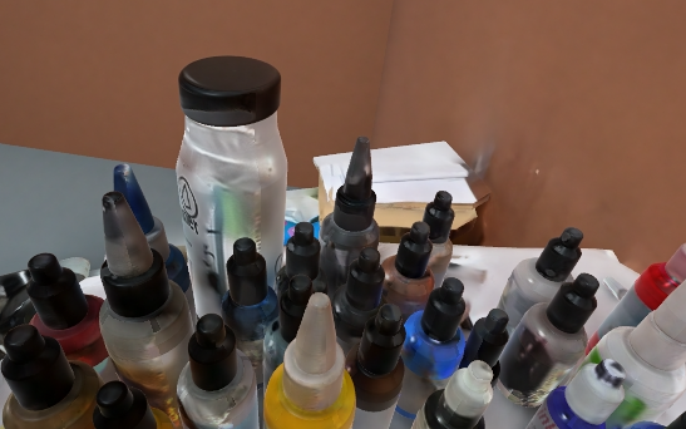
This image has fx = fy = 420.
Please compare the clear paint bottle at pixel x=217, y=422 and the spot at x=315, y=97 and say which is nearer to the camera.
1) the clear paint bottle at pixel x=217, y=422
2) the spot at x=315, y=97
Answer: 1
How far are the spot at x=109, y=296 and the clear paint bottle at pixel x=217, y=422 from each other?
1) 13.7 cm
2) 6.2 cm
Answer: 2
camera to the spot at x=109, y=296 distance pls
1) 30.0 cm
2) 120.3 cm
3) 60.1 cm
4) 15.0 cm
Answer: 4
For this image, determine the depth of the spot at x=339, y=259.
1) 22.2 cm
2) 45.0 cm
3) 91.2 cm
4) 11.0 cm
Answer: 1
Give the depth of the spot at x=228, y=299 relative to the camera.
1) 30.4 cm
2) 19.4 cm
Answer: 2
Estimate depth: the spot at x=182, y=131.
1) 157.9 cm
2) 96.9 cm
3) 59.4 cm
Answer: 1
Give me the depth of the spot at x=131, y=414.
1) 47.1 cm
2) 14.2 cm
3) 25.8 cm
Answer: 2
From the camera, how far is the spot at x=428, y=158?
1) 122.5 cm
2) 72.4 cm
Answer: 2
